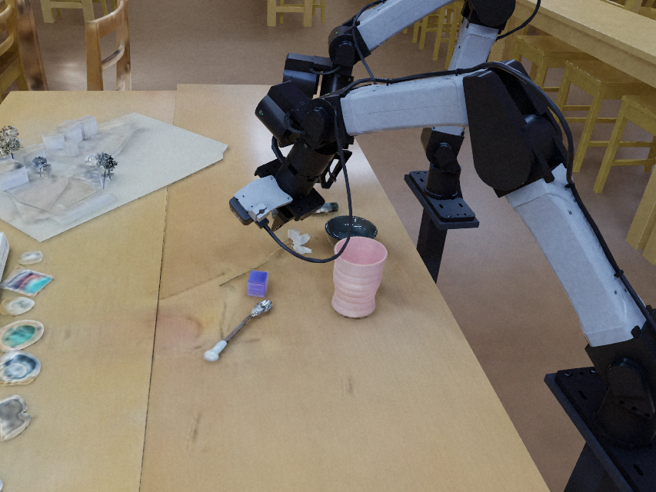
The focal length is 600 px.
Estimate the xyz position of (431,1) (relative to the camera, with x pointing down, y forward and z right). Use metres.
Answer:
(-0.402, 0.984, 0.171)

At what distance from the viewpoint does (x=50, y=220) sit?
1.059 m

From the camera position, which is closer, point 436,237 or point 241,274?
point 241,274

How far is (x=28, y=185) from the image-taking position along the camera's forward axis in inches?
45.07

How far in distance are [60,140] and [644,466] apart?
1212 millimetres

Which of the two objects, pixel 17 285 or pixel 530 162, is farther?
pixel 17 285

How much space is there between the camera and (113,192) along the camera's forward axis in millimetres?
1159

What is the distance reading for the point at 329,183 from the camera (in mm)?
1107

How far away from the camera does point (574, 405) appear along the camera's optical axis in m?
0.749

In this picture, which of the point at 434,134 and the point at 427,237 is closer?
the point at 434,134

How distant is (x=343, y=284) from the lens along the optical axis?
859mm

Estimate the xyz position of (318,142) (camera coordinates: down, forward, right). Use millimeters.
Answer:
(-136, 784, -13)

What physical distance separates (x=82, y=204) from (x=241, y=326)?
18.32 inches

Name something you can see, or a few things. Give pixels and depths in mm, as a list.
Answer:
- silver spoon (215,350): 802 mm
- pink cup (361,252): 904 mm
- small oval sticker (11,304): 862 mm
- green sticker (17,332): 814 mm

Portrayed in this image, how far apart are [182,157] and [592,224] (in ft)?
3.015

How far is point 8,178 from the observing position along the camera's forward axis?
3.670 feet

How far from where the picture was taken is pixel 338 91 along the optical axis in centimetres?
79.1

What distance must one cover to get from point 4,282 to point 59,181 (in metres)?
0.320
